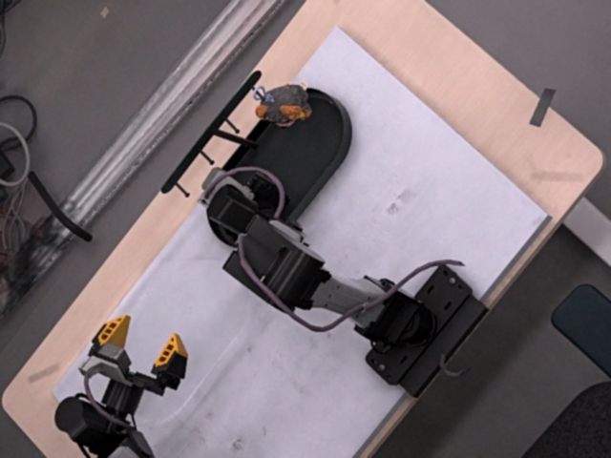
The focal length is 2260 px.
closer: the plush dog toy at 290,102 or point 566,231 - the plush dog toy at 290,102
the black oval tray at 294,153 camera depth - 3.68 metres
depth of point 431,150 - 3.57 metres
point 198,350 z distance from camera - 3.71 metres
point 215,137 observed depth - 3.78 metres
depth reading for point 474,176 - 3.53 metres
straight-line distance point 566,231 to the black oval tray at 294,153 - 0.68 metres
range to point 386,313 - 3.39 metres
